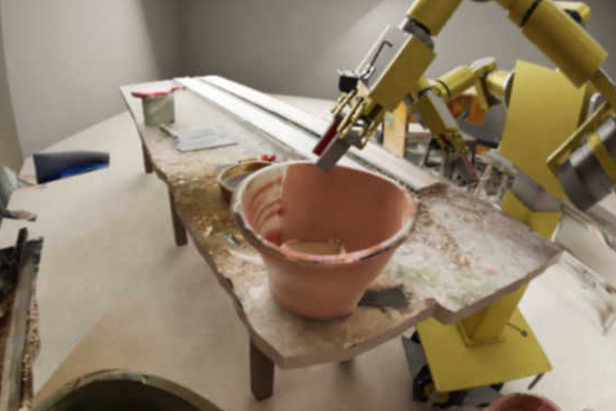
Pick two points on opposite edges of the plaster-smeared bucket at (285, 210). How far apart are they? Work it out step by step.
True span ≈ 25.0 cm
Edges: (267, 283), (357, 167)
Apparent span = sqrt((357 - 267)^2 + (283 - 167)^2) = 147 px
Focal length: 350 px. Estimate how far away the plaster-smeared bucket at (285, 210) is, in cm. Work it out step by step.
Distance = focal length * true span / apparent span = 350 * 25.0 / 147 = 59.5 cm
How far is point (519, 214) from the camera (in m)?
0.794
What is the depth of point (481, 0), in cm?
37.4
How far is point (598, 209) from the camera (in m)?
1.385
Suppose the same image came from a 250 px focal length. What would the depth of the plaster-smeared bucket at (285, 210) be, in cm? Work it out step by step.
Distance = focal length * true span / apparent span = 250 * 25.0 / 147 = 42.5 cm
